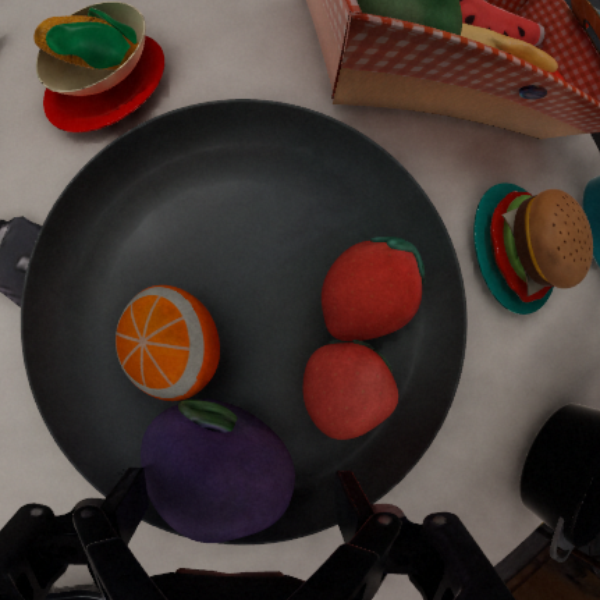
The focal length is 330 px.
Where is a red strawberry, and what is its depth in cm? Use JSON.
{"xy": [366, 279], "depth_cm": 14.1}
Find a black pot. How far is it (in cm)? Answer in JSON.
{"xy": [583, 492], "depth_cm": 12.2}
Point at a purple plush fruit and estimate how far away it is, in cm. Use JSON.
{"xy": [247, 490], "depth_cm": 12.1}
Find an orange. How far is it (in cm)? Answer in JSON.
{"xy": [185, 348], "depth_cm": 14.3}
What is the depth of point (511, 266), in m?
0.176
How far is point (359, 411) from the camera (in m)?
0.140
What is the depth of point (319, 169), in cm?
18.0
